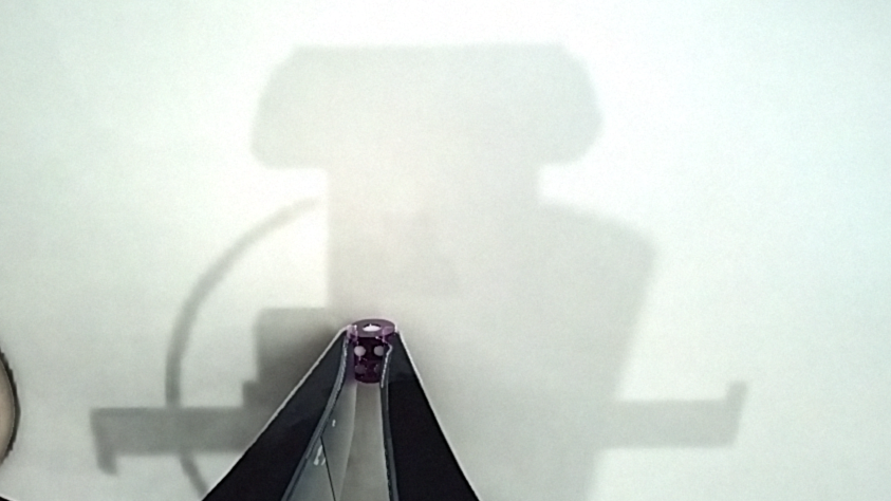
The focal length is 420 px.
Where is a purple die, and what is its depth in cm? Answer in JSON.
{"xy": [367, 346], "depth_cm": 10.1}
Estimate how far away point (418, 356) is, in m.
0.115
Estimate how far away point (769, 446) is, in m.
0.121
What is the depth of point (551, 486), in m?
0.123
